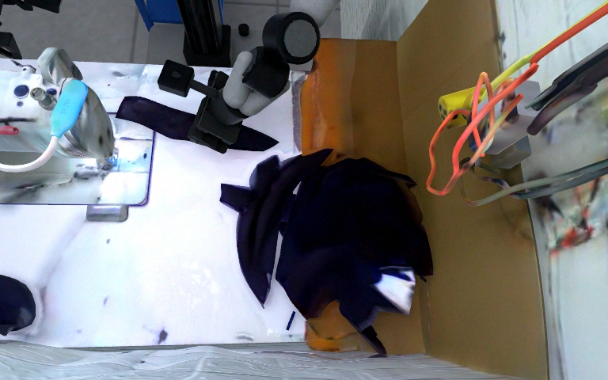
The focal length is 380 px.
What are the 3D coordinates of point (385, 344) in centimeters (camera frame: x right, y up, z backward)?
(13.8, -26.3, -64.8)

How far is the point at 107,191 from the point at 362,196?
1.490ft

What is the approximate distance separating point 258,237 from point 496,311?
0.38 meters

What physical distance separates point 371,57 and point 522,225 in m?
0.48

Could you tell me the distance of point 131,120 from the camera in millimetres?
719

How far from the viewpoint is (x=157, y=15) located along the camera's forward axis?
1449 mm

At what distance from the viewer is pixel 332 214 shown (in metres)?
0.66

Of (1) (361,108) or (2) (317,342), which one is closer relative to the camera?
(2) (317,342)

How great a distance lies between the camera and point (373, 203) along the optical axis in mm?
658

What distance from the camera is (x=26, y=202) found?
2.180 feet

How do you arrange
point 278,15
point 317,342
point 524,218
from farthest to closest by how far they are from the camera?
point 317,342, point 278,15, point 524,218

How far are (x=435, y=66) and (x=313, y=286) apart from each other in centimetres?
43.1

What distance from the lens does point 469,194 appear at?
55.7cm

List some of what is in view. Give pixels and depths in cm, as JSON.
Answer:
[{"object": "dark fabric strip", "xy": [138, 107], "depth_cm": 72.6}]

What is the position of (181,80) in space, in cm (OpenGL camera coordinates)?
(-17.7, 15.8, -55.0)

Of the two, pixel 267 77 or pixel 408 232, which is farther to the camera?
pixel 408 232

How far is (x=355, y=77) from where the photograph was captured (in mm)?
787

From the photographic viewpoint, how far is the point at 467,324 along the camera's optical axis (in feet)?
1.78
